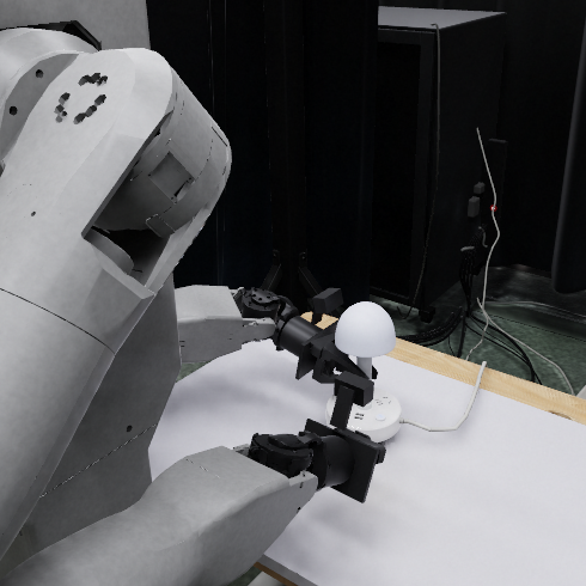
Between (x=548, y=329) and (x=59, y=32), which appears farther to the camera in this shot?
(x=548, y=329)

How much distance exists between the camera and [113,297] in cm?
47.7

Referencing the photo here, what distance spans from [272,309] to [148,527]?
1.935 ft

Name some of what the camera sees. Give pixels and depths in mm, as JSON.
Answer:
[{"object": "white table lamp", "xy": [373, 325], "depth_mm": 1043}]

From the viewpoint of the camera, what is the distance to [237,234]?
2.450 meters

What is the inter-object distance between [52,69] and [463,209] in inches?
91.91

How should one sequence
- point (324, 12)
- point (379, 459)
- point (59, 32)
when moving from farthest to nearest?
1. point (324, 12)
2. point (379, 459)
3. point (59, 32)

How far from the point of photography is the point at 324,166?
92.89 inches

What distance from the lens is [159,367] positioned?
80.8 cm

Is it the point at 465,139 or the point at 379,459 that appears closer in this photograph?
the point at 379,459

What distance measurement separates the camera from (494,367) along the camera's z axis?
2.419 meters

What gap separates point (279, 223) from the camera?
2.362 metres

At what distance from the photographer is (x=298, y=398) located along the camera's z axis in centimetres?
123.4

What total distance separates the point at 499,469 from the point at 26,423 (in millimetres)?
786

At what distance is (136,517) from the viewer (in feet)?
2.057

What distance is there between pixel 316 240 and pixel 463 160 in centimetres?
60.7

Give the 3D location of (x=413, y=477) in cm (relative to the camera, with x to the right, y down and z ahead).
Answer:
(16.9, 25.9, 105.2)

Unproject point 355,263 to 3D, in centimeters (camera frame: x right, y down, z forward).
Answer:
(20.5, -9.5, 243.3)
